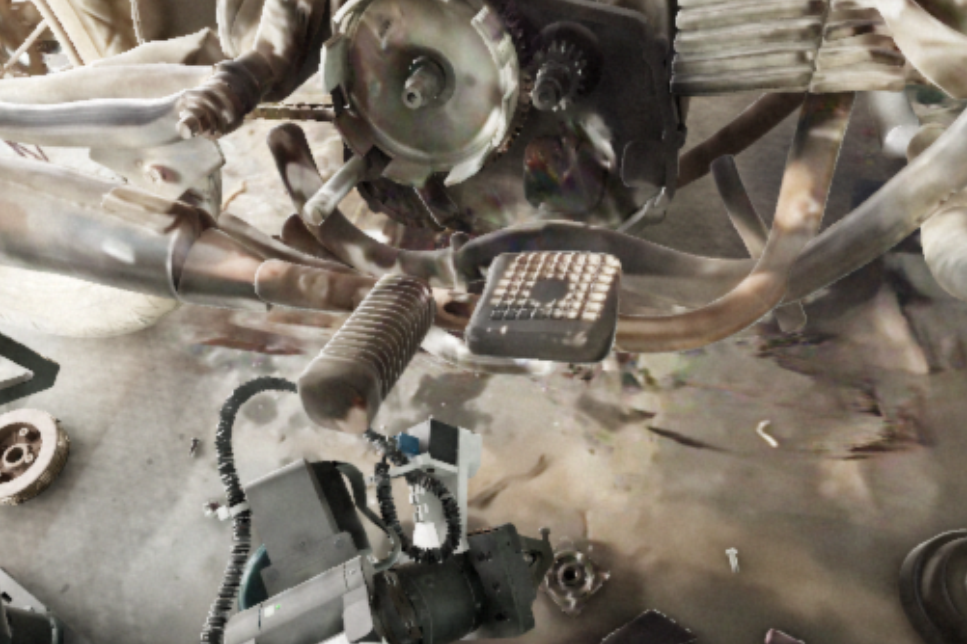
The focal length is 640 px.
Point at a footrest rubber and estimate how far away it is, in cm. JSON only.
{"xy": [359, 392], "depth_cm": 29.8}
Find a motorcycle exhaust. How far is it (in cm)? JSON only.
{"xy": [37, 195], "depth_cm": 41.4}
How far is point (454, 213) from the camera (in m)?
0.446
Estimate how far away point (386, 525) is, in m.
0.388
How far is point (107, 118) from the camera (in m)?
0.379
